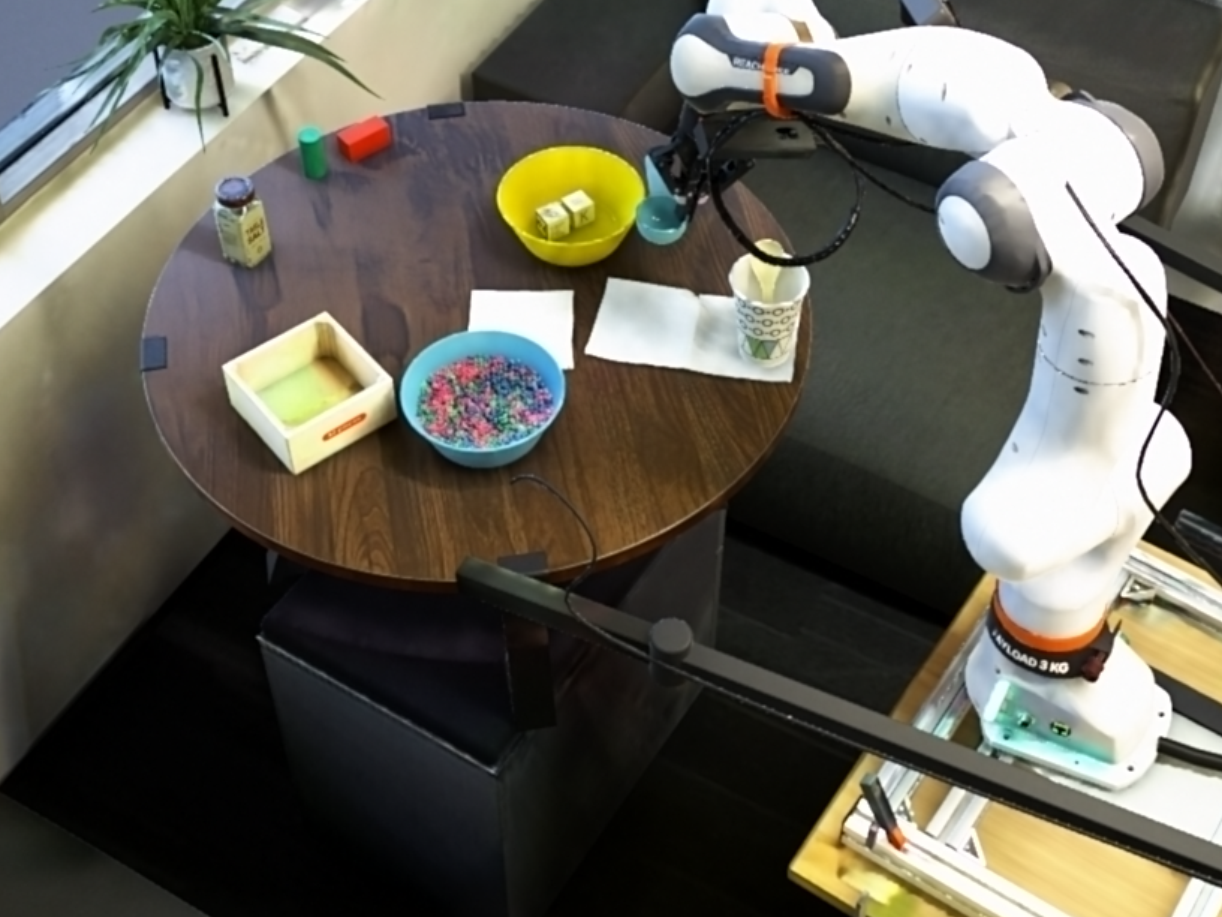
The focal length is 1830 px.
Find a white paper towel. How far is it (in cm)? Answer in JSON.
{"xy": [644, 324], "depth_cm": 213.4}
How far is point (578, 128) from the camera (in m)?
2.387
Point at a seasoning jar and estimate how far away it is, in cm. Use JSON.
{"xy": [244, 235], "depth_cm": 214.2}
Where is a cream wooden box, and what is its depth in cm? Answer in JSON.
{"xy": [339, 400], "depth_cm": 203.3}
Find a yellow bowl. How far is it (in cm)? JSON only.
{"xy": [533, 182], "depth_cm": 224.9}
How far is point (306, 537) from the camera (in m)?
1.909
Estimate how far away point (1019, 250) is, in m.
1.555
